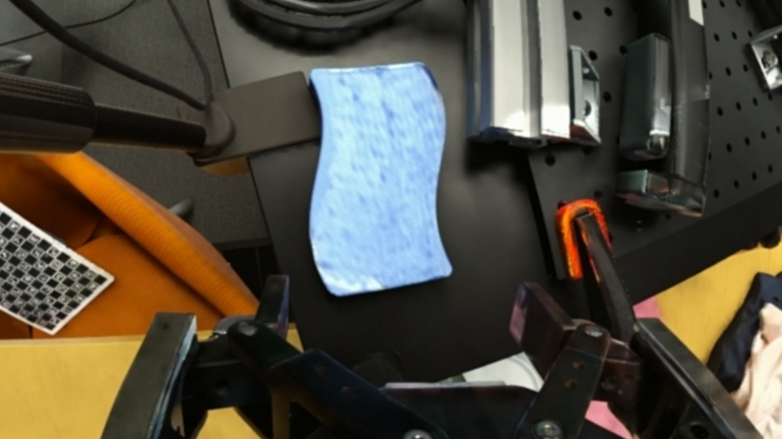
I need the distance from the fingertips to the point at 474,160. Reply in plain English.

The Euclidean distance from the gripper fingertips to the point at 474,160 is 9.6 centimeters.

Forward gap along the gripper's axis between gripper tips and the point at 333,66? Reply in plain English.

In the gripper's forward direction, the gap from the tips to the point at 333,66 measures 8.4 centimeters.

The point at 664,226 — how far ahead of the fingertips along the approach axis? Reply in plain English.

The remaining forward travel before the fingers are even with the point at 664,226 is 4.9 centimeters.

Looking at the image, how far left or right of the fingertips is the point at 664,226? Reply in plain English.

The lateral shift required before the jaws line up with the point at 664,226 is 17.2 centimeters to the right.

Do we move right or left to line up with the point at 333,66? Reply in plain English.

The point at 333,66 lies to the gripper's left.

